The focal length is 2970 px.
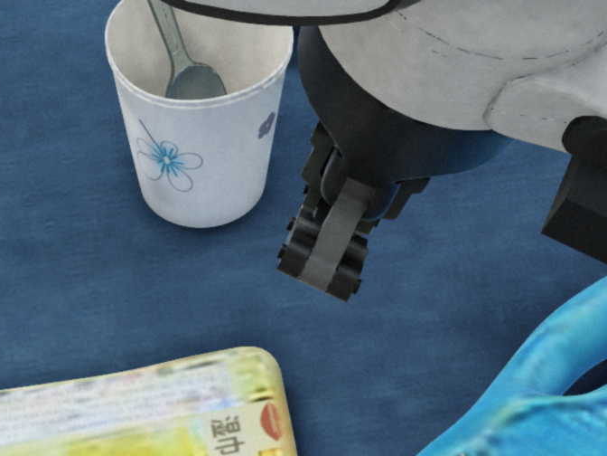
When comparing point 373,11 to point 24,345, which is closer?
point 373,11

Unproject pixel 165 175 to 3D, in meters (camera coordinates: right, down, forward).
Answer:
(-0.055, -0.021, 1.184)

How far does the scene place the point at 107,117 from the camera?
1.25 metres

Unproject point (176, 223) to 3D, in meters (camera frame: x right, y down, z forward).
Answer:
(-0.052, -0.002, 1.209)

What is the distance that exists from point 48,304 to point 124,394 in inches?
2.86

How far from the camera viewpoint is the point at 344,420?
1.15 meters

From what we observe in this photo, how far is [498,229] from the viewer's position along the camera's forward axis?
47.45 inches

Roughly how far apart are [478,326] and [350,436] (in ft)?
0.24

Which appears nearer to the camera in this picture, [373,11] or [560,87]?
[373,11]

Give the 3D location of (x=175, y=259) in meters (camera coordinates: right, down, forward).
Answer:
(-0.052, 0.013, 1.199)

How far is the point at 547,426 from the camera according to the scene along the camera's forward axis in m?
1.06

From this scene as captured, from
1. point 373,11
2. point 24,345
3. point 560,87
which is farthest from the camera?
point 24,345

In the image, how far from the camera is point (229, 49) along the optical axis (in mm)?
1205

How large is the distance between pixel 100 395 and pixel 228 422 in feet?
0.17

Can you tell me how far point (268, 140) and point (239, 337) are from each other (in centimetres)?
8.0

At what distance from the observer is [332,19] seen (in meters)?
0.77

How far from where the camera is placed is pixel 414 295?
3.886 feet

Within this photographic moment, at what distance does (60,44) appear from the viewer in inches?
50.24

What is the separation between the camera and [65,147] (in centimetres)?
123.8

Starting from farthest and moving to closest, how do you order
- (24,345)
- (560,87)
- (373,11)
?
(24,345) → (560,87) → (373,11)

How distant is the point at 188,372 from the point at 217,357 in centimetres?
1.3

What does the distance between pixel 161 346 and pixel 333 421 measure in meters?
0.08
